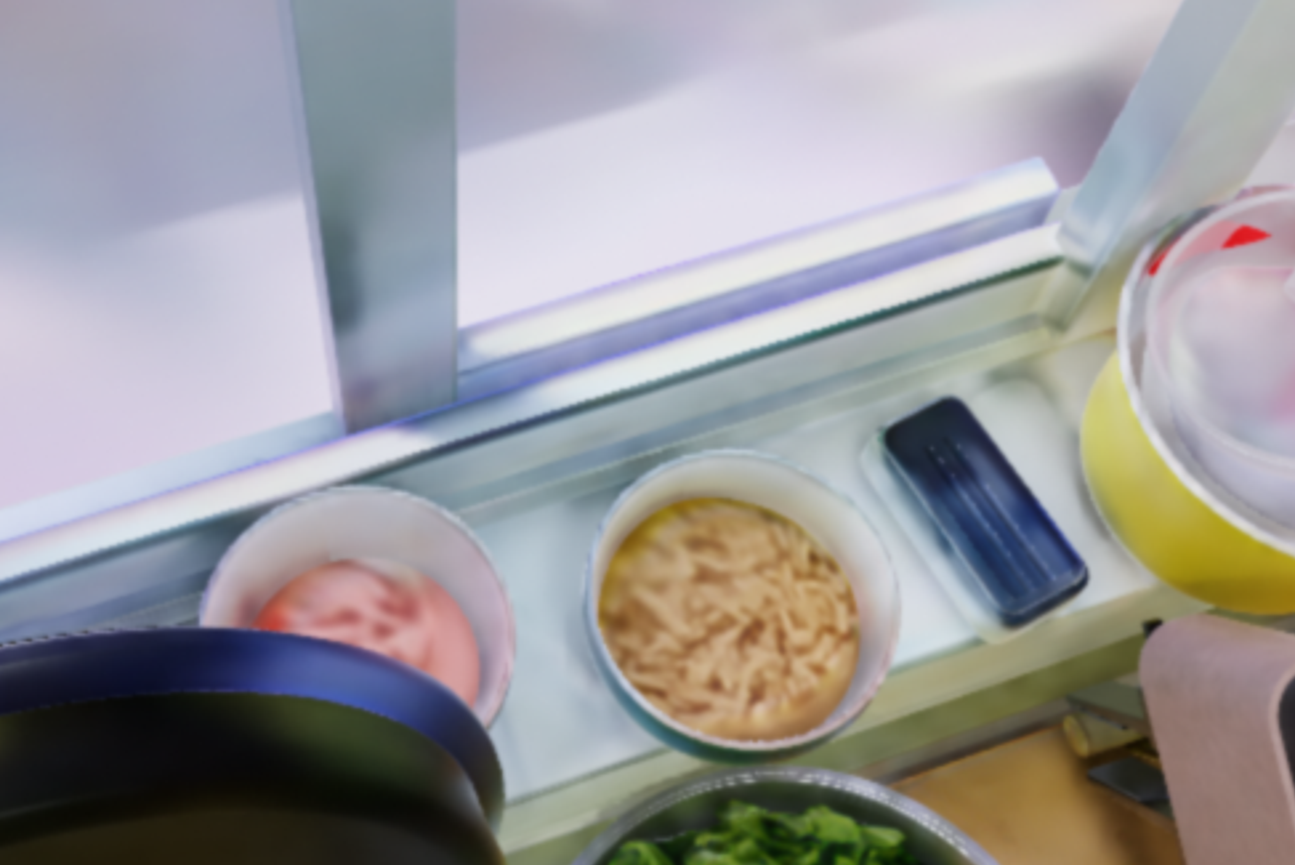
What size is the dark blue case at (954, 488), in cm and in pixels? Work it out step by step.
Physical size ≈ 10.7 cm
Edges: (903, 415), (1045, 619)
Size in the image = √((1045 - 903)² + (619 - 415)²) = 249 px
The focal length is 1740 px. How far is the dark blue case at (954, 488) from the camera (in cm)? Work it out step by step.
Distance from the camera = focal length × physical size / size in the image = 1740 × 10.7 / 249 = 74.8 cm
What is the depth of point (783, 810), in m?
0.798
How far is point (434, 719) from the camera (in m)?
0.560
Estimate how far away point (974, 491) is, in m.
0.774
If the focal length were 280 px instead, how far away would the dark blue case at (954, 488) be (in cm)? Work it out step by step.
Distance from the camera = focal length × physical size / size in the image = 280 × 10.7 / 249 = 12.0 cm
